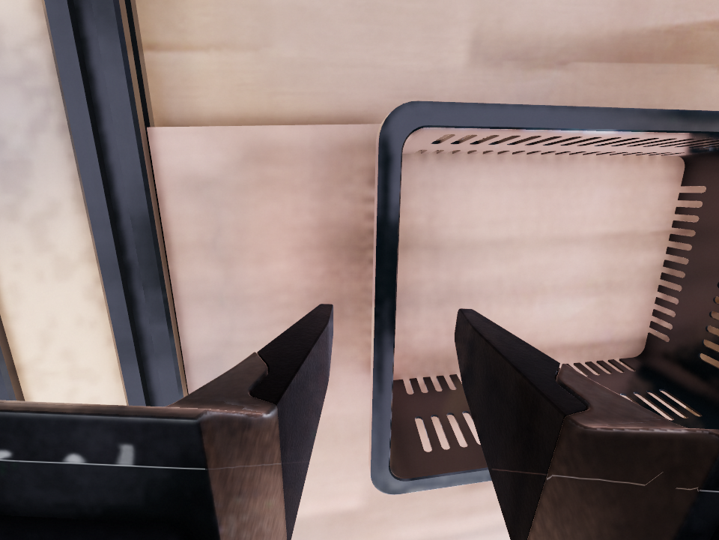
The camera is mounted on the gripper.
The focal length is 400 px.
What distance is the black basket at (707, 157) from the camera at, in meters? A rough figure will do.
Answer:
0.16 meters.
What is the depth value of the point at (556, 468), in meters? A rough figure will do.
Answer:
0.06 meters.
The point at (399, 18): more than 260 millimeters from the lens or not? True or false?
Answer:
False.
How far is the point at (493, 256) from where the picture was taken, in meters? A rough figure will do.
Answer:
0.17 meters.
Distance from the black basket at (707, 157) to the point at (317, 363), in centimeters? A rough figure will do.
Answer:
18 centimeters.
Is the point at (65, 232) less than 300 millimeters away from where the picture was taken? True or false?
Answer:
True.
